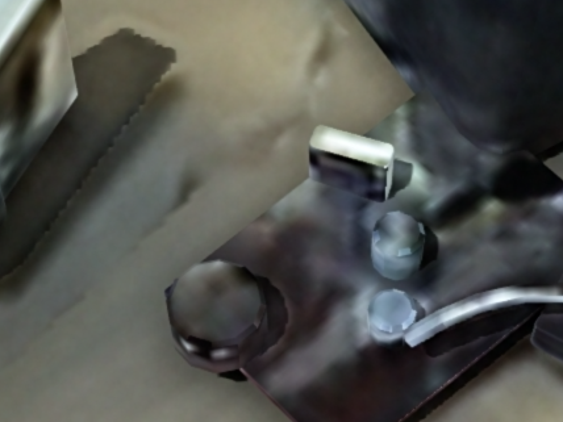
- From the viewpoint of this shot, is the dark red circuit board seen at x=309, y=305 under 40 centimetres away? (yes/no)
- yes
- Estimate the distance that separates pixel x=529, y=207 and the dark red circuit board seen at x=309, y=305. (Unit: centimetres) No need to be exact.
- approximately 4 centimetres
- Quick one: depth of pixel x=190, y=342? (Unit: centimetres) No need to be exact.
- approximately 23 centimetres
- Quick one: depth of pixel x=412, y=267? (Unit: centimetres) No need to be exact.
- approximately 24 centimetres
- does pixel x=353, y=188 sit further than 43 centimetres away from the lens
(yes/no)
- no
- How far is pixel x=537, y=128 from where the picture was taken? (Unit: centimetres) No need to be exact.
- approximately 25 centimetres
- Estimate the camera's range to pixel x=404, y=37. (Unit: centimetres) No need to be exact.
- approximately 26 centimetres
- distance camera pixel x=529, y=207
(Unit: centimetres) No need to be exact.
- approximately 25 centimetres
